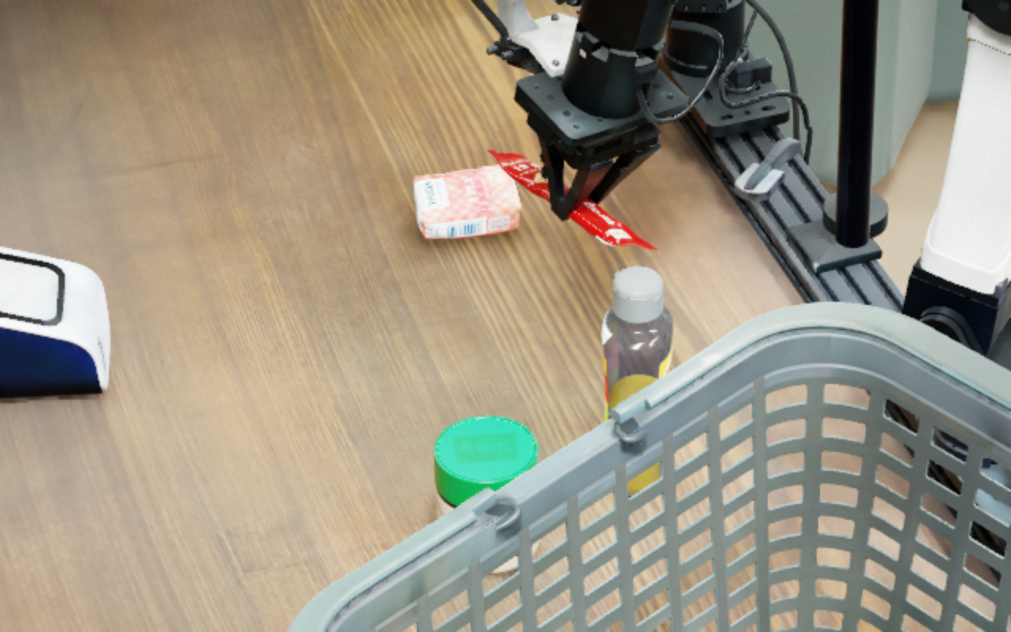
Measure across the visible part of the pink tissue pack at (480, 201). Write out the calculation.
Actual span ~ 7.6 cm
Opposite edges: (417, 210), (517, 196)
Span in the image = sqrt((517 - 417)**2 + (210 - 196)**2) = 101 px
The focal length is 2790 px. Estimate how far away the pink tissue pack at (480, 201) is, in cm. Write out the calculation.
Depth = focal length * actual span / span in the image = 2790 * 7.6 / 101 = 209.9 cm
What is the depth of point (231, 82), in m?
2.280
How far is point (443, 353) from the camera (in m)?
1.992
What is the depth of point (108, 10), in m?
2.376
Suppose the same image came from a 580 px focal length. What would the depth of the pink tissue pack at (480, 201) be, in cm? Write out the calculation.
Depth = focal length * actual span / span in the image = 580 * 7.6 / 101 = 43.6 cm
